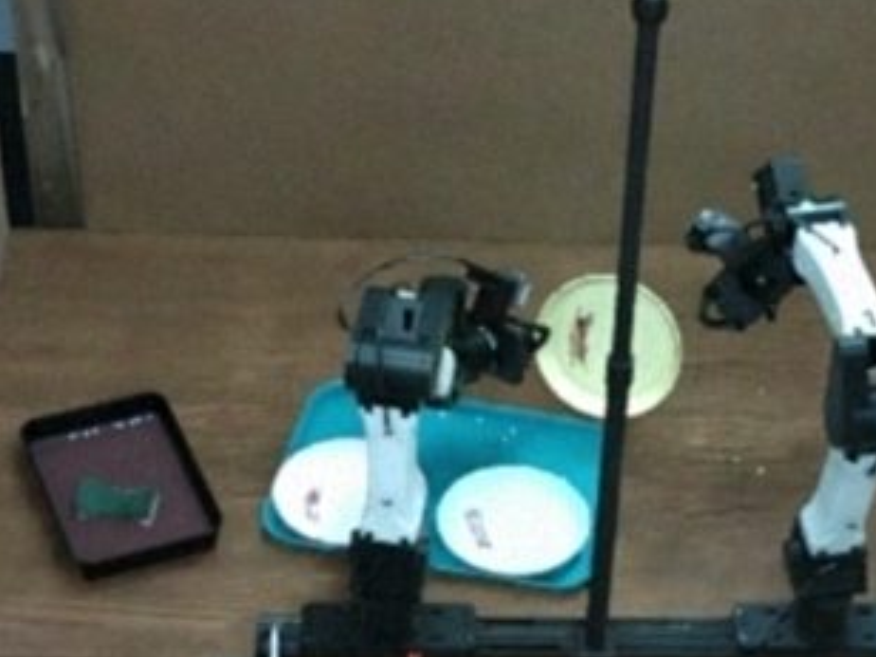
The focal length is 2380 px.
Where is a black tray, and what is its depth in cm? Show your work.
Pixel: (129, 442)
Edges: (51, 513), (192, 456)
Span in the image = √((192 − 51)² + (513 − 456)²) = 152 px
True span ≈ 18.5 cm
Distance = focal length × true span ÷ span in the image = 2380 × 18.5 ÷ 152 = 289.7 cm
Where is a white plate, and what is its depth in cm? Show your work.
Pixel: (516, 538)
Edges: (438, 521), (588, 521)
Span in the image = 588 − 438 = 150 px
True span ≈ 18.1 cm
Distance = focal length × true span ÷ span in the image = 2380 × 18.1 ÷ 150 = 287.2 cm
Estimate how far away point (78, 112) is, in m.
3.135
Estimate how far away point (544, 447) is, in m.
2.996
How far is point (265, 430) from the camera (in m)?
2.992
